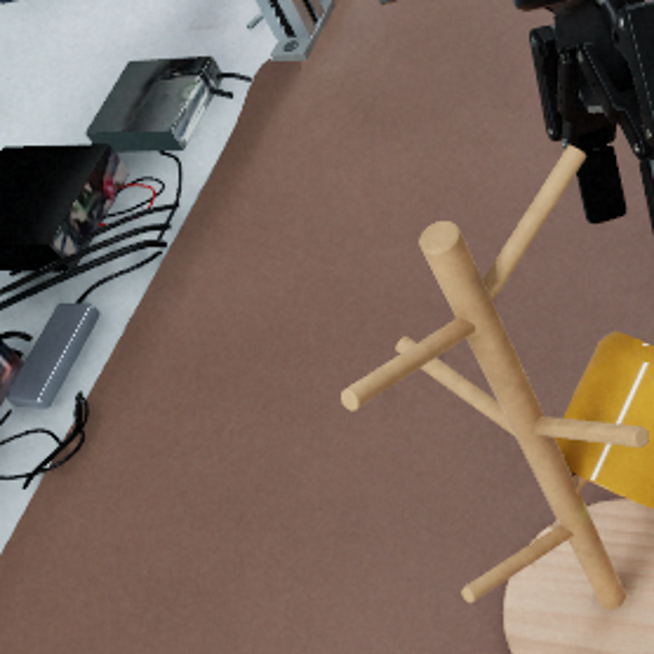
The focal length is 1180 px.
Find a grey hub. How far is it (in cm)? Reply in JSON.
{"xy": [52, 358], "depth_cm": 97.6}
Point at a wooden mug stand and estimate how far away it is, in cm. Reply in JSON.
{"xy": [643, 575], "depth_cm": 69.5}
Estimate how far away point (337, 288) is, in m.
0.94
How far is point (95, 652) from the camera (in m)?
0.81
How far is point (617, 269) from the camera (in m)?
0.86
